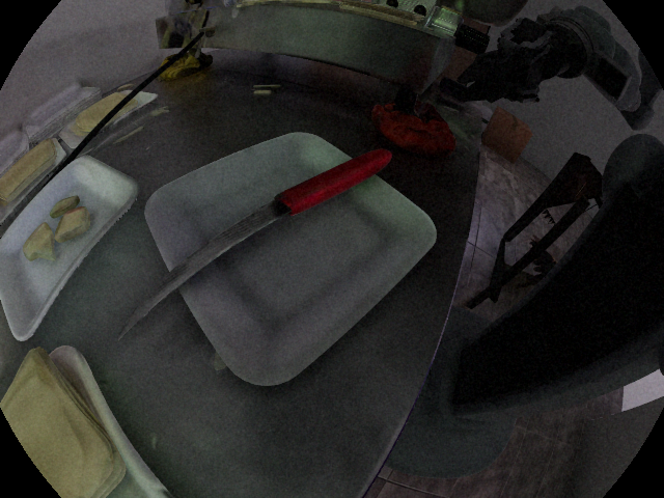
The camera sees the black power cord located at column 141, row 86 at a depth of 8in.
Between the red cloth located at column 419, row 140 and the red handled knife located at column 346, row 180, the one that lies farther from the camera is the red cloth.
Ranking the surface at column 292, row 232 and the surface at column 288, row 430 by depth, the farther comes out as the surface at column 292, row 232.
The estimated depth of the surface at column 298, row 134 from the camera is 8in.
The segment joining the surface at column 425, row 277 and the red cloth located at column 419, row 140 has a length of 6in.
